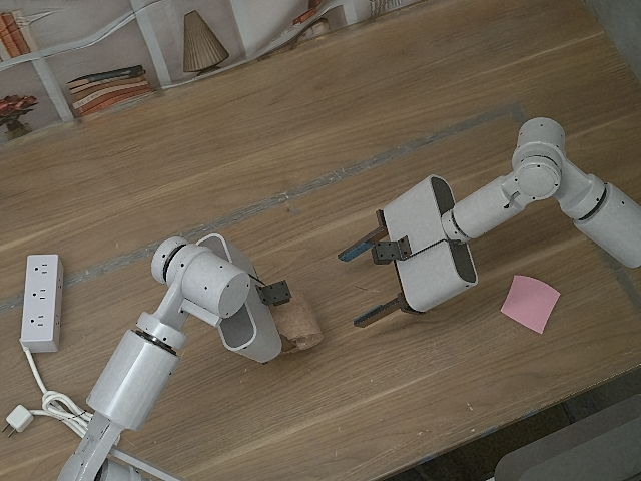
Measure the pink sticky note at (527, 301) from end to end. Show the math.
Real size ≈ 7.0 cm
Edge pixels: (508, 292), (550, 312)
Size in the image = √((550 - 508)² + (312 - 292)²) = 47 px
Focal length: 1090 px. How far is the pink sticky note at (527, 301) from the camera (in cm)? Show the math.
Distance from the camera = focal length · real size / size in the image = 1090 · 7.0 / 47 = 162.3 cm
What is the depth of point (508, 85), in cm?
186.0
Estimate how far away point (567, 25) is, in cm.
192.3
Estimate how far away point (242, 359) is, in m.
1.621
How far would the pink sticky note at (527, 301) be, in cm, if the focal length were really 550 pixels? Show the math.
Distance from the camera = focal length · real size / size in the image = 550 · 7.0 / 47 = 81.9 cm
